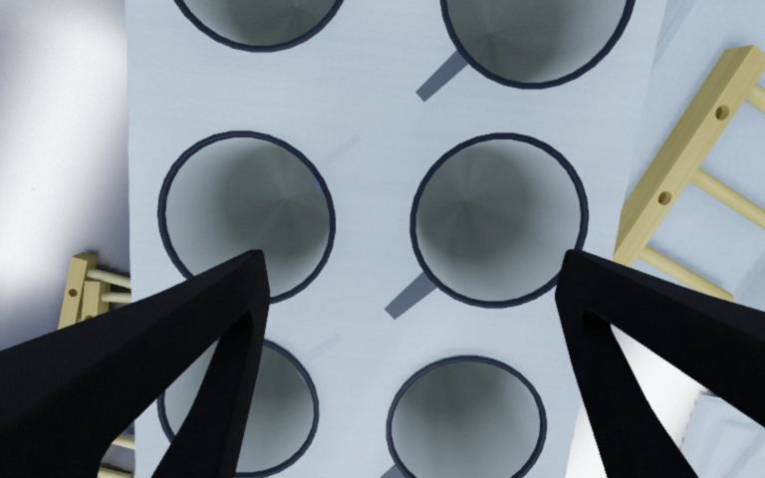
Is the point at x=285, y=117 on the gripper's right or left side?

Left

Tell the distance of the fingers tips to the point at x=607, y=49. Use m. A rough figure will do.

0.08 m

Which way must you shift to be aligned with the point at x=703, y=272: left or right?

Right

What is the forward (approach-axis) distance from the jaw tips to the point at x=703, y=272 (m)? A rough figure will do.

0.15 m

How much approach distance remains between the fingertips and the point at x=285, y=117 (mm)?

42 mm

